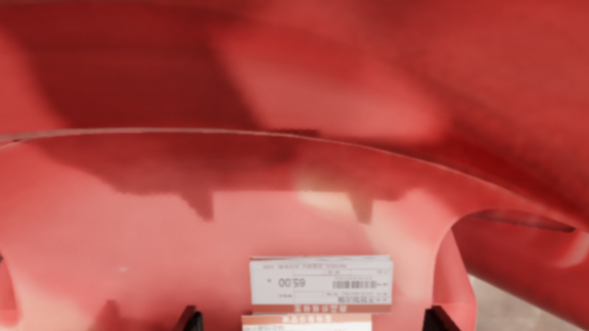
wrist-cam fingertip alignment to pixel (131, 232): 12.0 cm to the left, 0.9 cm up
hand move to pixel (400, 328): 6.9 cm to the right, 6.4 cm down, 7.0 cm forward
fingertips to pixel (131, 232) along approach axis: 7.7 cm
